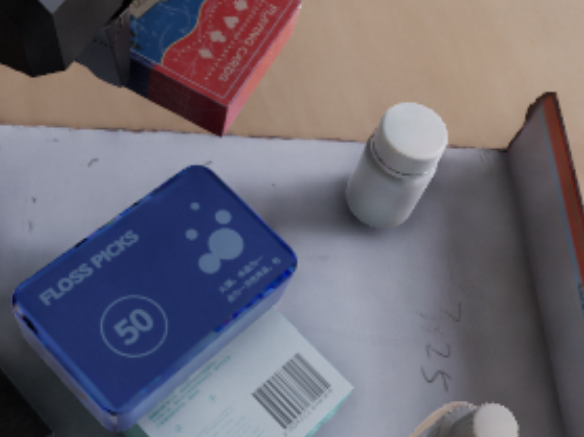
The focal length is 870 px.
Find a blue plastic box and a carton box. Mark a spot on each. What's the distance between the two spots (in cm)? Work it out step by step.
Blue plastic box: at (130, 279), depth ~ 30.7 cm
Carton box: at (271, 364), depth ~ 33.1 cm
Gap in the image plane ~ 5.9 cm
Depth gap = 33.1 - 30.7 = 2.4 cm
Straight-line distance = sqrt(gap in the image plane**2 + depth gap**2) = sqrt(5.9**2 + 2.4**2) = 6.4 cm
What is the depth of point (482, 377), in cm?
38.3
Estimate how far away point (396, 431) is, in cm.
36.4
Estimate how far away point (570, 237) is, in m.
0.381
